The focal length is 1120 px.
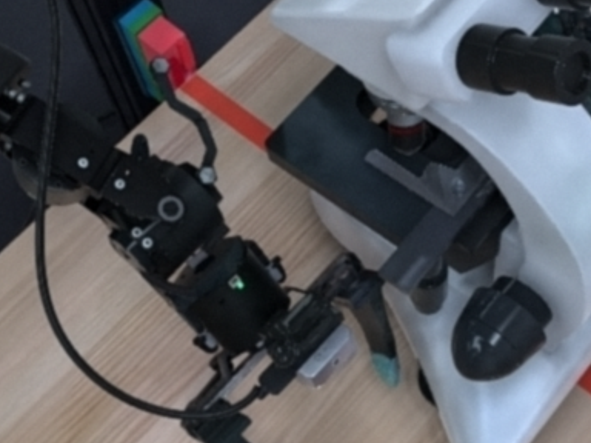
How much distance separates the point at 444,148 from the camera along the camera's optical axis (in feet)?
2.363

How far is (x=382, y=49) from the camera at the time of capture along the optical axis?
0.583 meters

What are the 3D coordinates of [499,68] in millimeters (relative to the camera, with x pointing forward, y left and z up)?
(515, -94, 71)

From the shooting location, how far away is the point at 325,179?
27.88 inches

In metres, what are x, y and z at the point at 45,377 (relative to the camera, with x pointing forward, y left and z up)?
(0.872, 0.190, -0.120)

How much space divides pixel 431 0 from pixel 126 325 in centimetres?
43.6

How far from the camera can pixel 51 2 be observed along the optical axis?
2.145 ft

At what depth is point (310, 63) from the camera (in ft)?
3.216

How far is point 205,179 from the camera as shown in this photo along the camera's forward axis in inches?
28.01

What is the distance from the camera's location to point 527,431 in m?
0.755

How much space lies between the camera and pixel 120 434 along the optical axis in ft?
2.766

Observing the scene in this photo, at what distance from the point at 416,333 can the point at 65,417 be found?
0.272m

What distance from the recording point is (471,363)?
2.267 feet

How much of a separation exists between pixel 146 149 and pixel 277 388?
0.201 metres

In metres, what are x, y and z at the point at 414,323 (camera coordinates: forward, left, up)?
(0.816, -0.087, -0.075)
